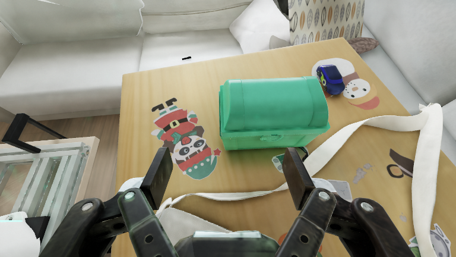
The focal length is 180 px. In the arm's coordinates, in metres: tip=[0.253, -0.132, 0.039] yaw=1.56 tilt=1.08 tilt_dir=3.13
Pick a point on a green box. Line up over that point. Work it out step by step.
Green box: pixel (256, 113)
Going straight down, the gripper lands at: (228, 181)
Gap right in the picture ≈ 0.033 m
Gap up in the picture ≈ 0.055 m
Picture right, in the arm's axes = (cos(yaw), sin(yaw)) = (cos(1.56), sin(1.56)) = (0.011, 1.000)
Picture up, in the arm's axes = (-sin(yaw), cos(yaw)) = (-1.000, 0.011)
Move = gap right × picture right + gap up × picture up = 0.033 × (0.011, 1.000) + 0.055 × (-1.000, 0.011) = (-0.055, 0.034) m
Goal = tip + move = (0.253, -0.132) + (-0.055, 0.034) = (0.198, -0.098) m
Distance to move = √((-0.055)² + 0.034²) = 0.065 m
Lined up to begin with (within 0.02 m)? 0.065 ≥ 0.02, so no
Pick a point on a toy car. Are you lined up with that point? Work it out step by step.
Toy car: pixel (336, 86)
Going straight down, the gripper lands at: (228, 181)
Gap right in the picture ≈ 0.198 m
Gap up in the picture ≈ 0.164 m
Picture right, in the arm's axes = (cos(yaw), sin(yaw)) = (cos(1.56), sin(1.56)) = (0.011, 1.000)
Picture up, in the arm's axes = (-sin(yaw), cos(yaw)) = (-1.000, 0.011)
Move = gap right × picture right + gap up × picture up = 0.198 × (0.011, 1.000) + 0.164 × (-1.000, 0.011) = (-0.162, 0.200) m
Goal = tip + move = (0.253, -0.132) + (-0.162, 0.200) = (0.091, 0.068) m
Distance to move = √((-0.162)² + 0.200²) = 0.257 m
Lined up (within 0.02 m)? 0.257 ≥ 0.02, so no
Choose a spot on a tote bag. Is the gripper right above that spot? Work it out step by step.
Tote bag: pixel (432, 135)
Going straight down, the gripper lands at: (228, 181)
Gap right in the picture ≈ 0.311 m
Gap up in the picture ≈ 0.062 m
Picture right, in the arm's axes = (cos(yaw), sin(yaw)) = (cos(1.56), sin(1.56)) = (0.011, 1.000)
Picture up, in the arm's axes = (-sin(yaw), cos(yaw)) = (-1.000, 0.011)
Move = gap right × picture right + gap up × picture up = 0.311 × (0.011, 1.000) + 0.062 × (-1.000, 0.011) = (-0.059, 0.312) m
Goal = tip + move = (0.253, -0.132) + (-0.059, 0.312) = (0.194, 0.180) m
Distance to move = √((-0.059)² + 0.312²) = 0.318 m
Lined up (within 0.02 m)? 0.318 ≥ 0.02, so no
